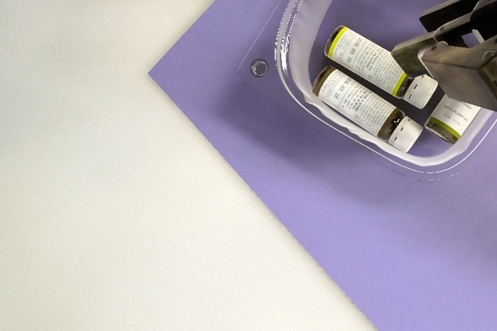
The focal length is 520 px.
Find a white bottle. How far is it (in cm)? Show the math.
Location: (384, 74)
Edge pixels: (329, 37), (410, 84)
Size in the image = √((410 − 329)² + (84 − 37)²) = 94 px
Real size ≈ 6.4 cm
Depth = focal length × real size ÷ size in the image = 520 × 6.4 ÷ 94 = 35.4 cm
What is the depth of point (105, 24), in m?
0.43
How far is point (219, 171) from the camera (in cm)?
39.9
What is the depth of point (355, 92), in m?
0.35
